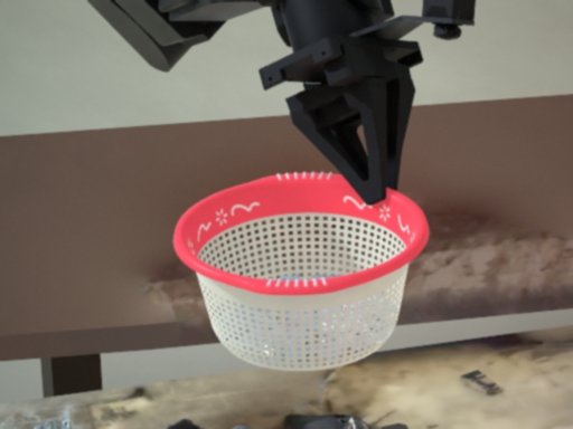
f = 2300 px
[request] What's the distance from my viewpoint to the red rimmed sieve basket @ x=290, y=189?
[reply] 1.51 meters
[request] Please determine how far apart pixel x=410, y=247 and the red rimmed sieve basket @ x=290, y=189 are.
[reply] 0.13 meters
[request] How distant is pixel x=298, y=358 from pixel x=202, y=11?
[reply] 0.31 meters
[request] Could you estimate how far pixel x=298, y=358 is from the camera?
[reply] 1.42 meters
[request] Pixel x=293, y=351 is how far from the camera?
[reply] 1.42 meters
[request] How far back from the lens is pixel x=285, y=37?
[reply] 1.52 meters
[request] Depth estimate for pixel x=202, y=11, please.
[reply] 1.61 meters
